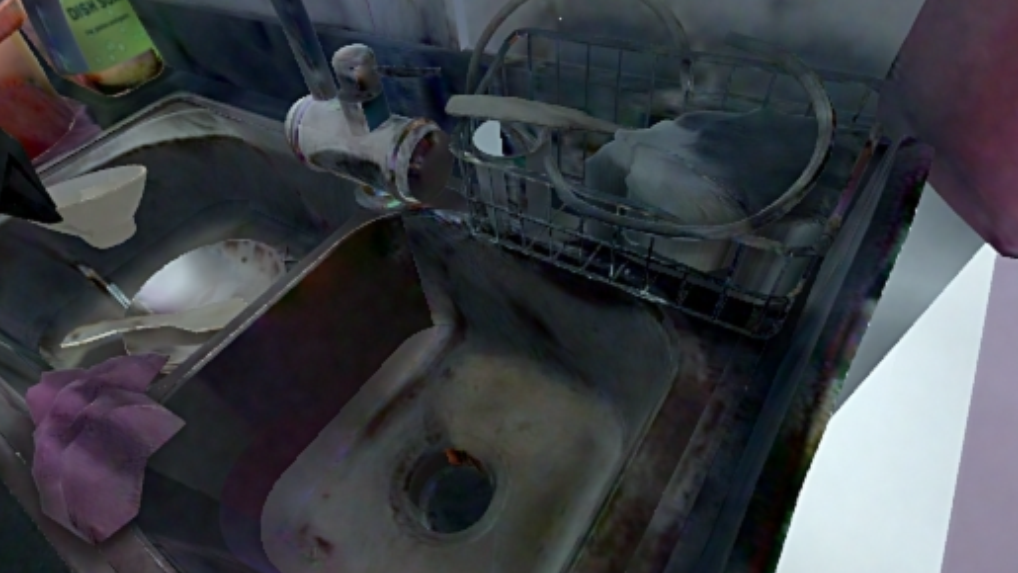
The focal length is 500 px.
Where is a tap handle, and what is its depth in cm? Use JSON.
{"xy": [364, 72], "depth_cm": 38.2}
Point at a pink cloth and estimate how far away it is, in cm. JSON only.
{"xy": [70, 461], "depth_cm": 30.3}
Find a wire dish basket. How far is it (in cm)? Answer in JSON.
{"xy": [791, 62], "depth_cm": 27.6}
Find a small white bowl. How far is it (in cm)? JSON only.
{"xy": [113, 210], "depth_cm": 48.3}
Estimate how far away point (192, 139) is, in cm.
68.0
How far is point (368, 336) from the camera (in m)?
0.515
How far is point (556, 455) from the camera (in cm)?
47.2
